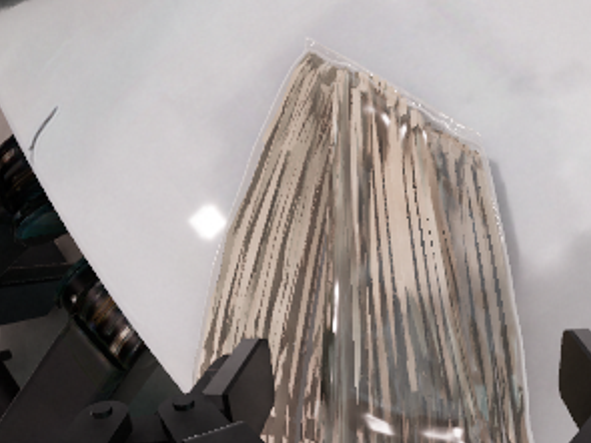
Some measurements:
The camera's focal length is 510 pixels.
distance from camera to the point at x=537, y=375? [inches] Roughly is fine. 8 inches
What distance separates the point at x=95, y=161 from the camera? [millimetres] 262 millimetres
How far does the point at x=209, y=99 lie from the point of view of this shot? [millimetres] 249 millimetres
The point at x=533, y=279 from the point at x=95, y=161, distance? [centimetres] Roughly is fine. 23 centimetres
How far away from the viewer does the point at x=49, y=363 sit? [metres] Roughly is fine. 0.50 metres
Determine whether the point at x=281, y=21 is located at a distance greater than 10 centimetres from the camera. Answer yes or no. Yes
